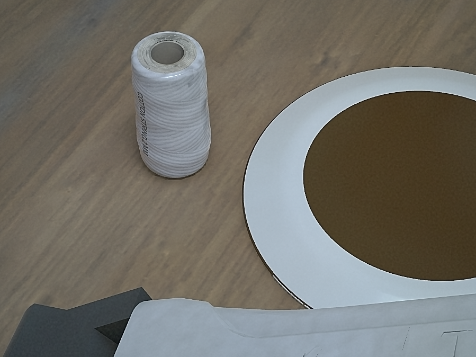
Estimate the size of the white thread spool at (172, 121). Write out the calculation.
True size ≈ 10.7 cm
Edges: (166, 31), (176, 177)
Size in the image = √((176 - 166)² + (177 - 31)²) = 146 px
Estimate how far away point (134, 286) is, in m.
0.779
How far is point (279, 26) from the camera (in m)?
0.955
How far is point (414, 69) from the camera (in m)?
0.913
